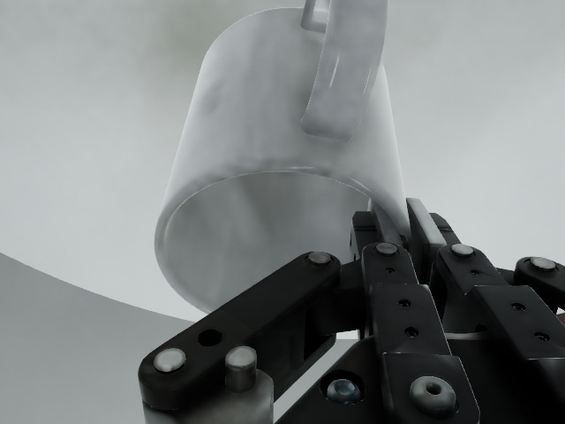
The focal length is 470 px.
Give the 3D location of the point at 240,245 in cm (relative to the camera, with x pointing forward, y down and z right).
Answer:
(19.5, 1.4, -1.7)

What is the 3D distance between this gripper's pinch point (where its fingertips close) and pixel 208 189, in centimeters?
7.4

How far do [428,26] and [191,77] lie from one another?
0.509 ft

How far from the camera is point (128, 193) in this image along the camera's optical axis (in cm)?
40.1

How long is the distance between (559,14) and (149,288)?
42.7 cm

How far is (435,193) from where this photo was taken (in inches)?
15.32

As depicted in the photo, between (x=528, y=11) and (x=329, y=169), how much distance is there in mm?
234

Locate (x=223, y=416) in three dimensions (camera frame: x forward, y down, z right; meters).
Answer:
(0.084, 0.036, -0.010)

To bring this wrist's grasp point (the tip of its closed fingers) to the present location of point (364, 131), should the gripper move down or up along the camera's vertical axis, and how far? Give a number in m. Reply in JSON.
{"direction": "up", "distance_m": 0.028}

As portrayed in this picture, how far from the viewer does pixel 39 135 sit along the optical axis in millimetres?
360

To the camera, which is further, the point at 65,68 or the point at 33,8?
the point at 65,68

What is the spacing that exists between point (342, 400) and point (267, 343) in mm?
23

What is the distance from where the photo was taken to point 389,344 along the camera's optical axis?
8.5 cm

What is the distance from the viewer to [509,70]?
1.009 feet

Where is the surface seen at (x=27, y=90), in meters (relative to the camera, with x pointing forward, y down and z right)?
(0.331, -0.085, -0.178)

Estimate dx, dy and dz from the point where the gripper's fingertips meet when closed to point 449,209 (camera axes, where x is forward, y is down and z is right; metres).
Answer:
(0.232, -0.006, 0.104)

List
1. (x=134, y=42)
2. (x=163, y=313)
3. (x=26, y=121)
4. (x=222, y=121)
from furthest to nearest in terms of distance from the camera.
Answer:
(x=163, y=313) > (x=26, y=121) > (x=134, y=42) > (x=222, y=121)

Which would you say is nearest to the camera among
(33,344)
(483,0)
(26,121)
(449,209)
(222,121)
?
(222,121)

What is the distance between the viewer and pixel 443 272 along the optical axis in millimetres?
121

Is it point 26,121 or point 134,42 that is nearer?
point 134,42

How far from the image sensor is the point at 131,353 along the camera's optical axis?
0.743 metres

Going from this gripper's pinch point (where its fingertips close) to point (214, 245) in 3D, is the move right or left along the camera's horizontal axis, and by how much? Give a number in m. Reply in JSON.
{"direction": "left", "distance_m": 0.065}

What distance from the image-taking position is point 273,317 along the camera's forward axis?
0.100m

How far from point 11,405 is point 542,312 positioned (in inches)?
28.50

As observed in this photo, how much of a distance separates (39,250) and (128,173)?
153mm

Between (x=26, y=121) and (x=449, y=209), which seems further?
(x=449, y=209)

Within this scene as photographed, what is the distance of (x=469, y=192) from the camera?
1.271 feet
